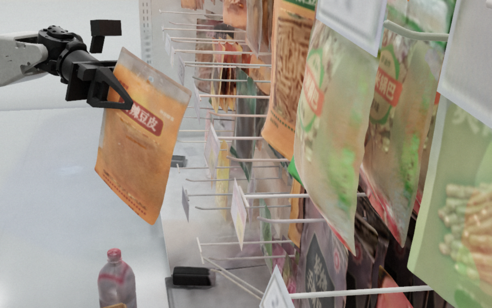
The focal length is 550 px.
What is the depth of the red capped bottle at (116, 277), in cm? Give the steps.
Real size: about 8.8 cm
Opposite edges: (97, 279), (134, 277)
Apparent size = sqrt((134 - 97)^2 + (279 - 277)^2) = 37 px
Distance from the camera = focal length * real size / apparent size = 550 * 8.8 / 37 = 130.8 cm
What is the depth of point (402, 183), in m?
0.489
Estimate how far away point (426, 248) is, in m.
0.456
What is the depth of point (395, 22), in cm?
50.2
